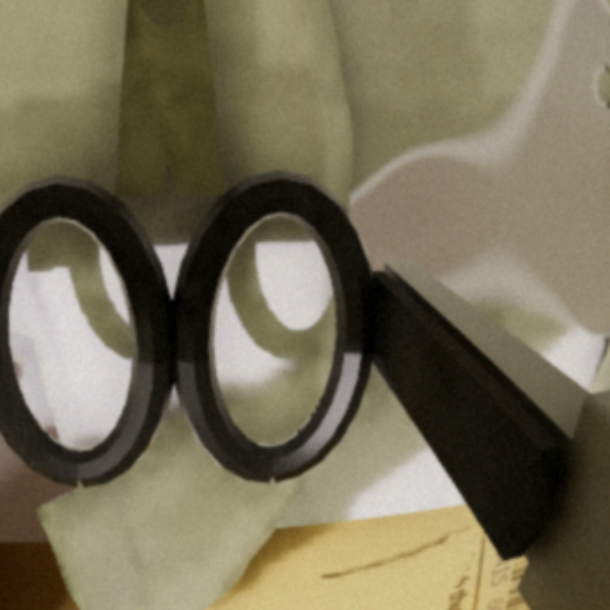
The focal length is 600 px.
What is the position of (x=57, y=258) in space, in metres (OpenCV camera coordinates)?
(-0.044, -0.008, 0.100)

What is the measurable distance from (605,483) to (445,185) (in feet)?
0.28

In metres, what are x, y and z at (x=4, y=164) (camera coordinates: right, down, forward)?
(-0.053, -0.025, 0.094)

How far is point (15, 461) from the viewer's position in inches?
4.44

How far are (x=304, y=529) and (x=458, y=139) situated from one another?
93mm

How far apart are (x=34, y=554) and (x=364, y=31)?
136 millimetres

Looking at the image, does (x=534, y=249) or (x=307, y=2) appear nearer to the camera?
(x=307, y=2)

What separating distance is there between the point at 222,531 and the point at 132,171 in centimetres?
8.3

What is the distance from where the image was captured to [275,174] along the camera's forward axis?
0.07 m

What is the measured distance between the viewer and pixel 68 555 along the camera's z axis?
0.12m

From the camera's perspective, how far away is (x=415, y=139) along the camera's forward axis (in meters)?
0.11

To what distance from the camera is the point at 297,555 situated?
0.455 ft

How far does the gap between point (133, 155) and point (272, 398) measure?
6.0cm

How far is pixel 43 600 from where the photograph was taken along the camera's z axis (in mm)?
130

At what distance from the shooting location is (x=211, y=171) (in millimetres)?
72

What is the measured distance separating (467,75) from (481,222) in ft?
0.10

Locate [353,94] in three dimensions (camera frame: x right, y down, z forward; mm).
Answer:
(10, -39, 108)

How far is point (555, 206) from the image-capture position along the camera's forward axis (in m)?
0.12

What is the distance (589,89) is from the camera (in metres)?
0.12
